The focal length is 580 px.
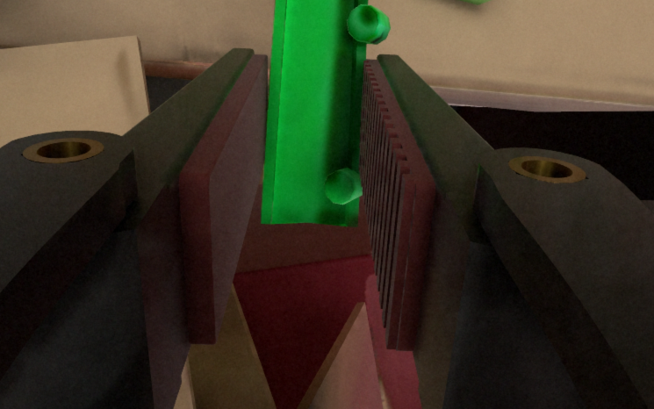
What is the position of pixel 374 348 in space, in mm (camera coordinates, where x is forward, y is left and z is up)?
(314, -26, -78)

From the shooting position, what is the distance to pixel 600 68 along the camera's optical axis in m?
0.253

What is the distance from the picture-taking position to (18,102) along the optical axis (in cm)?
16.3

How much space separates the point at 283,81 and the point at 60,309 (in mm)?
83

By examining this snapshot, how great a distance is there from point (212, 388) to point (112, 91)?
91 millimetres

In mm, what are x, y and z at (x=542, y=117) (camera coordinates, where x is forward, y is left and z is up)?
(854, -318, 129)

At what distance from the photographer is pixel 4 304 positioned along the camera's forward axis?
28mm

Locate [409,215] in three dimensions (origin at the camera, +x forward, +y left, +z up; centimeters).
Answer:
(6.0, -0.9, -0.1)

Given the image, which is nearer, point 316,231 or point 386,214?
point 386,214

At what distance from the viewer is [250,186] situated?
9.7 centimetres

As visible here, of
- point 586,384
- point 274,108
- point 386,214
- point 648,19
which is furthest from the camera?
point 648,19

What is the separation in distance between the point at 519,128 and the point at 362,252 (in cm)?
68.5

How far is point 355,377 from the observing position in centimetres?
22.9

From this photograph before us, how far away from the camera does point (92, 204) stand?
3.8 cm

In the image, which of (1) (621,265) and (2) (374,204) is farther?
(2) (374,204)

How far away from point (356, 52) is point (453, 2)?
0.138 metres

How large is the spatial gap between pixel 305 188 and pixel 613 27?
194mm

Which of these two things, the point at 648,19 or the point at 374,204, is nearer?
the point at 374,204

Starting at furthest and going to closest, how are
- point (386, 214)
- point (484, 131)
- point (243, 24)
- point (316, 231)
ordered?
point (484, 131)
point (316, 231)
point (243, 24)
point (386, 214)

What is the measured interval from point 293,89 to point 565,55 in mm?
174

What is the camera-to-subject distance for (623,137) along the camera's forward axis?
669mm

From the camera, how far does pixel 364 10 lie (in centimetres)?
11.3

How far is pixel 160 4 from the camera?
0.725 ft
